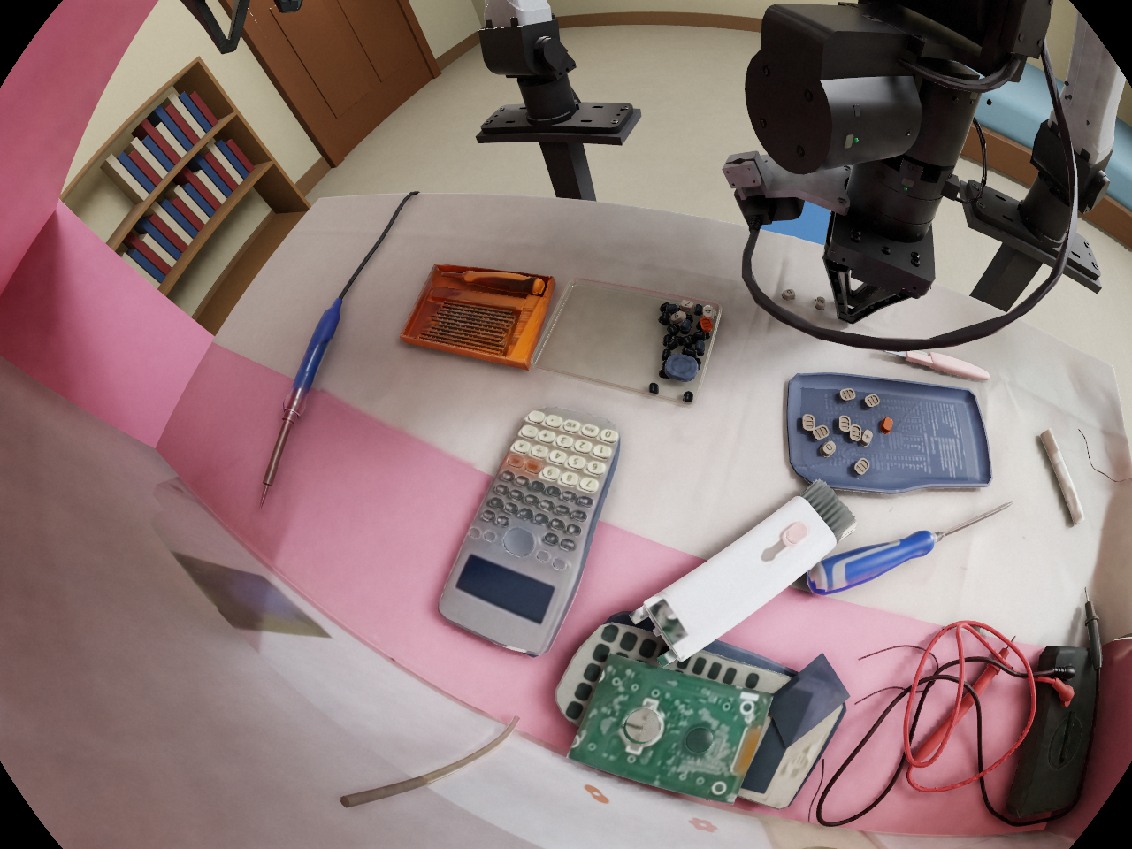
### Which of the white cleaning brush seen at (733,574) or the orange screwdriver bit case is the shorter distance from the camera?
The white cleaning brush

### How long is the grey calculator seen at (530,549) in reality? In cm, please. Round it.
16 cm

